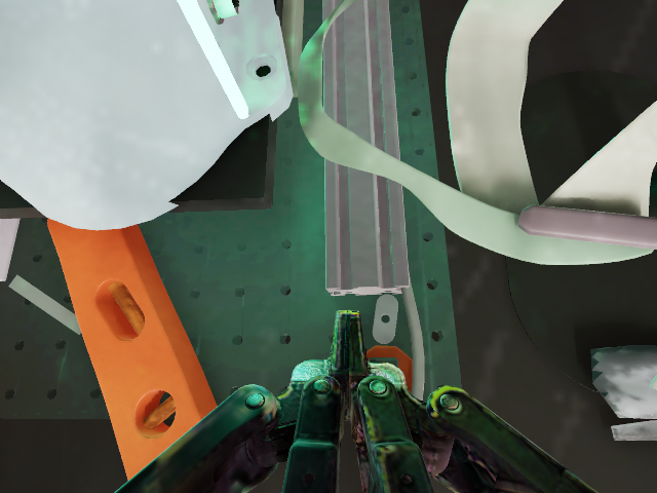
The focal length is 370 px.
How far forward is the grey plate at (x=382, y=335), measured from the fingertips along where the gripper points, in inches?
0.7 in
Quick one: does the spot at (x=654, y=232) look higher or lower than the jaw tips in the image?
higher
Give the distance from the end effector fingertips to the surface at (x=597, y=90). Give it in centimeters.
20.4 cm
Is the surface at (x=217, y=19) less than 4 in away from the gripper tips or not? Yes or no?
no
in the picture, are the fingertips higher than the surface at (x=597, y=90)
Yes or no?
no
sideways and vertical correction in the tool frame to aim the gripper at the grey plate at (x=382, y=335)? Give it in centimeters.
right by 2.0 cm and down by 1.9 cm
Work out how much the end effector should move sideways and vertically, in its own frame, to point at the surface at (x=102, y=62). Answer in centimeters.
left by 8.2 cm and up by 10.0 cm
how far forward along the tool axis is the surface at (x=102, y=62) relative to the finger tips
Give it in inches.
0.5 in
